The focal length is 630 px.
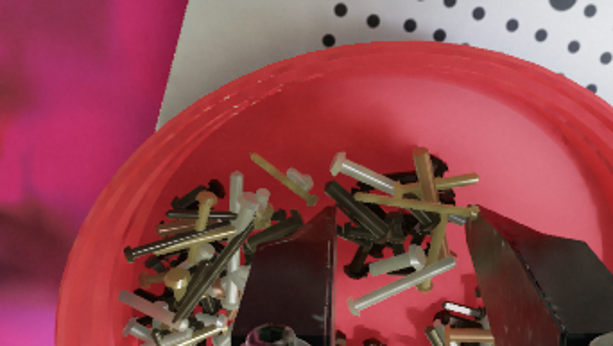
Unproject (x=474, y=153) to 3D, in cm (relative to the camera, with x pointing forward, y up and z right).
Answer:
(13.7, 0.4, 3.7)

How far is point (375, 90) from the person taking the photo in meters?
0.133

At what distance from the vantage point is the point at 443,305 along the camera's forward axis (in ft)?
0.479

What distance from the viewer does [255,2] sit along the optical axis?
0.430ft

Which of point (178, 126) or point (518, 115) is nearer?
point (178, 126)

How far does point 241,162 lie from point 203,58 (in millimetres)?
23

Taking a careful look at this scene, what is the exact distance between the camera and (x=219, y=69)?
0.136 m

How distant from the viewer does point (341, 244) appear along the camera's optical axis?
0.145 metres

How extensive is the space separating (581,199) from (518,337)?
0.201 feet

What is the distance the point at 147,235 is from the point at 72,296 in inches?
0.97

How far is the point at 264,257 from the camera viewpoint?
9.4 cm

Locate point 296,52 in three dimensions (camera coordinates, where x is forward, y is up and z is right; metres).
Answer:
(0.134, 0.025, -0.002)

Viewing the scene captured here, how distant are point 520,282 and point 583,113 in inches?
1.63

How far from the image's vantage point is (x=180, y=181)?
142 mm

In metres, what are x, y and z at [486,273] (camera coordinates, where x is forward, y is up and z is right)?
(0.111, -0.018, 0.032)

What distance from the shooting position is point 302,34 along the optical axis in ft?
0.435

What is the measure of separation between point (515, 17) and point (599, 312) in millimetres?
73

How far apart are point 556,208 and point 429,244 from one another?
3.1 cm

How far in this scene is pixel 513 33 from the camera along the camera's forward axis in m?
0.130
